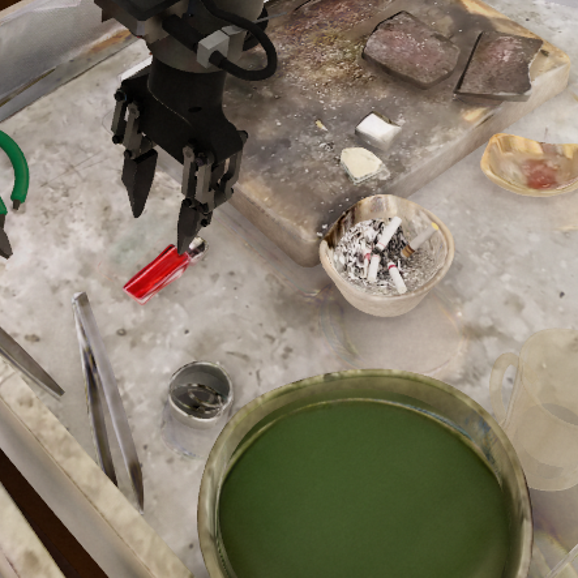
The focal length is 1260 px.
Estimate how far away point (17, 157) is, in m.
1.002
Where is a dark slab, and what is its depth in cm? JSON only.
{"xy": [414, 56], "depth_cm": 102.9}
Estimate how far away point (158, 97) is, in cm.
80.1
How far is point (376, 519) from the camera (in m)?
0.749
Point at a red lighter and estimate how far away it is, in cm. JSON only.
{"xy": [163, 265], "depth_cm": 94.0}
